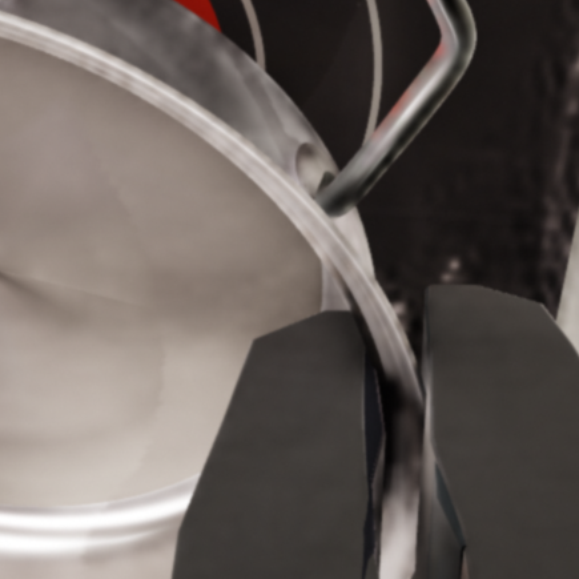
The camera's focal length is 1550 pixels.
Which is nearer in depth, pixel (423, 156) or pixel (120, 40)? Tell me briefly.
Pixel (120, 40).
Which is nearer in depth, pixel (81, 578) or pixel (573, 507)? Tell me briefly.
Pixel (573, 507).
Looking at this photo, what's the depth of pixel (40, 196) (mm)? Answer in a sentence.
The camera is 163 mm from pixel (40, 196).
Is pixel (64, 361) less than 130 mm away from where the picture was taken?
Nope.
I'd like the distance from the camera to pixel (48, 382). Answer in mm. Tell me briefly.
Close to 179 mm.
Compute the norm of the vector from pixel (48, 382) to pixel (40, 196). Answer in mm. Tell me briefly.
Estimated: 26 mm.
